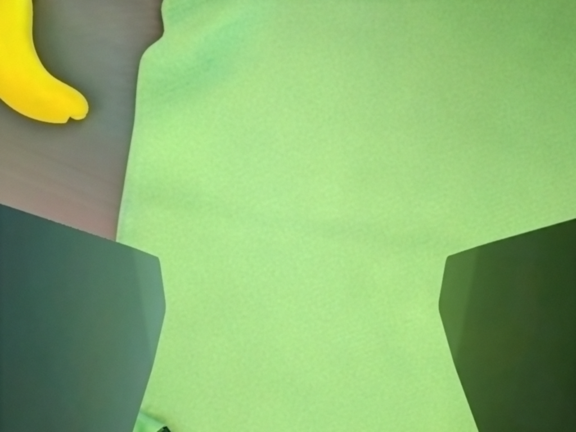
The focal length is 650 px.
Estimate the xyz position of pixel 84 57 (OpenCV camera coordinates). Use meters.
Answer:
(-0.084, -0.066, 0.269)

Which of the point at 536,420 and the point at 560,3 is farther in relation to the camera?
the point at 560,3

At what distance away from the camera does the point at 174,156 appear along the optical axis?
0.881ft

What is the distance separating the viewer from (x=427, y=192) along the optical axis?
0.902 feet

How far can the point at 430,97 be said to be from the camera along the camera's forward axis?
0.903 feet

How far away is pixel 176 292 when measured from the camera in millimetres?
269

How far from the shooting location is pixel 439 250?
27.5 cm

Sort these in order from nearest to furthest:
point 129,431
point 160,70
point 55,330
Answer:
point 55,330 → point 129,431 → point 160,70

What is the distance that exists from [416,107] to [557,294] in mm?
216

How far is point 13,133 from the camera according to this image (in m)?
0.267

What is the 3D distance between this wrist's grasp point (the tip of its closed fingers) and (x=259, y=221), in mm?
160

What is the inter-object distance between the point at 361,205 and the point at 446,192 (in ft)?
0.122

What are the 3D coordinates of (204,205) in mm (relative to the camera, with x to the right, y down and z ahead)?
(-35, -4, 269)

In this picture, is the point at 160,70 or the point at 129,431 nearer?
the point at 129,431

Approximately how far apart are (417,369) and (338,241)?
0.210ft

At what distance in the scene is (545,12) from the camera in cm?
27.8

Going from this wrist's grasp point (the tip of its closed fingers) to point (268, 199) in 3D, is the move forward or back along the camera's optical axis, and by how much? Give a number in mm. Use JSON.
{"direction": "forward", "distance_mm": 159}

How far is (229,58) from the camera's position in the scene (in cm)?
27.0

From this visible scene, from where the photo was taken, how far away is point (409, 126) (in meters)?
0.275

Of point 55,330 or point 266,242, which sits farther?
point 266,242

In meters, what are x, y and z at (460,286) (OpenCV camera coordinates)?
(0.027, 0.011, 0.100)

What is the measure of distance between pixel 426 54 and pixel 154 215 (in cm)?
13.3

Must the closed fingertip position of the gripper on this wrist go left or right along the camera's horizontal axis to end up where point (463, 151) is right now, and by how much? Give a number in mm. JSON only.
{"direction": "right", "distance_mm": 72}

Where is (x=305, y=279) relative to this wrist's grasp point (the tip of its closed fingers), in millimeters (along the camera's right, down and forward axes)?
(5, 16, 160)

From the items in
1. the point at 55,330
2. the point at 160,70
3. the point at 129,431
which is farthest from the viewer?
the point at 160,70

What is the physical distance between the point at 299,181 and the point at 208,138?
42mm

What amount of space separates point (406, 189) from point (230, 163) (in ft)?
0.246
